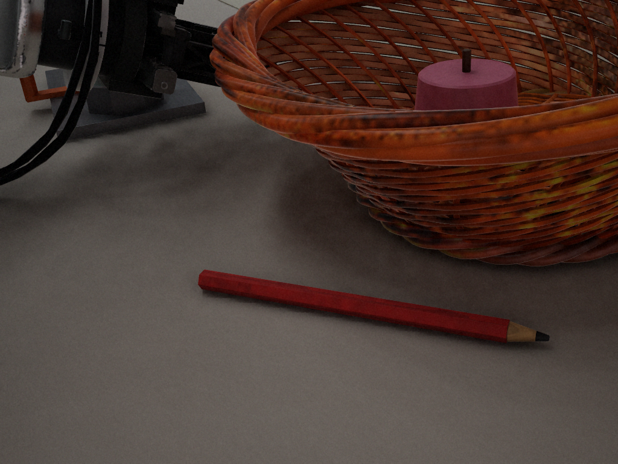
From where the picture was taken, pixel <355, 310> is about 277 mm away.
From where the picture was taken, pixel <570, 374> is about 242 mm away.
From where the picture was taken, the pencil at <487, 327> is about 257 mm away.
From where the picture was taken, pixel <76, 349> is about 278 mm away.
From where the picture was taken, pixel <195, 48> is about 409 mm away.
